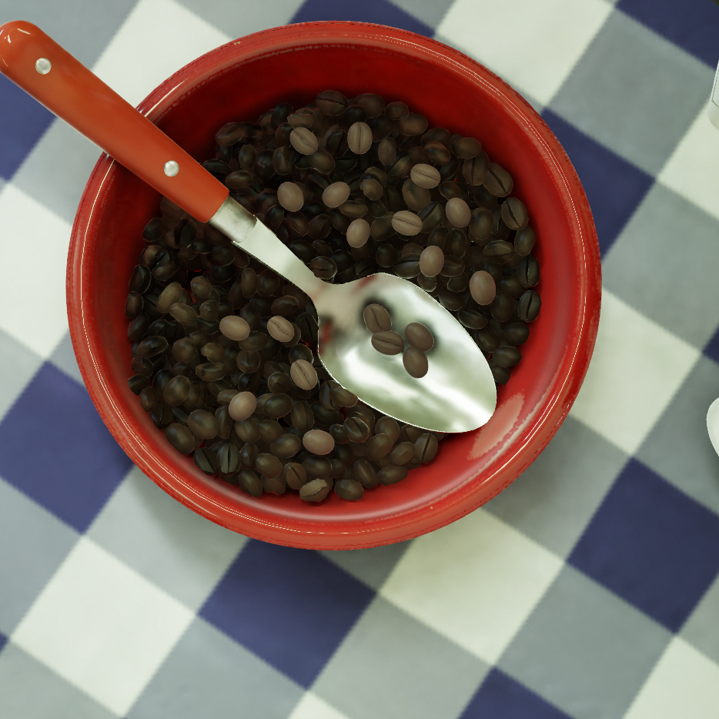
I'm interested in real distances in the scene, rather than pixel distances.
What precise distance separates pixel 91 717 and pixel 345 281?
0.160 meters

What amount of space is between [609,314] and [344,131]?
106 mm

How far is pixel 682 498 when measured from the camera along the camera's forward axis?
91.5 cm

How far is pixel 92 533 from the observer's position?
0.909 metres

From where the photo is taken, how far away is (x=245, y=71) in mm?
881

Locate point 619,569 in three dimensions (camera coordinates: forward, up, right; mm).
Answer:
(911, -67, 83)

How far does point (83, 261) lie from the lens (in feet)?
2.835

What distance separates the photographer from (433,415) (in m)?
0.898

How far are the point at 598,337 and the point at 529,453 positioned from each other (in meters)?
0.077

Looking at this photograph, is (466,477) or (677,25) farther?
(677,25)

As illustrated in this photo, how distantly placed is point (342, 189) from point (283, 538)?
11.4 cm

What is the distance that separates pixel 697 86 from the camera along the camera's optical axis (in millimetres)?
934

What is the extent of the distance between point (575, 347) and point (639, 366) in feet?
0.207

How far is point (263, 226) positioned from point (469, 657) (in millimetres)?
153

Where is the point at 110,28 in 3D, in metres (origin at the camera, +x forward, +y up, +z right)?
(0.933, 0.108, -0.082)

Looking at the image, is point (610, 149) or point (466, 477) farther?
point (610, 149)

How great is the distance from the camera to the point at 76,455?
0.912 m

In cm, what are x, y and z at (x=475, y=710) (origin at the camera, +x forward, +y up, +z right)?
(90.4, -11.2, 3.7)

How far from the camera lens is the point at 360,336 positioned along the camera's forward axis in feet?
2.969

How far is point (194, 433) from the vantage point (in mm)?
884
